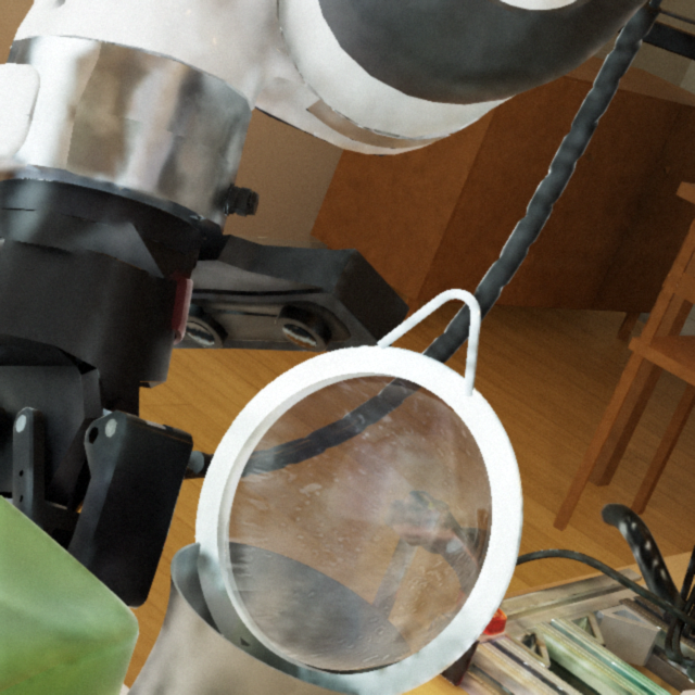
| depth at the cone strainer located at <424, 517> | 54.8 cm |
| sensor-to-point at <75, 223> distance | 58.8 cm |
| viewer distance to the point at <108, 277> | 58.8 cm |
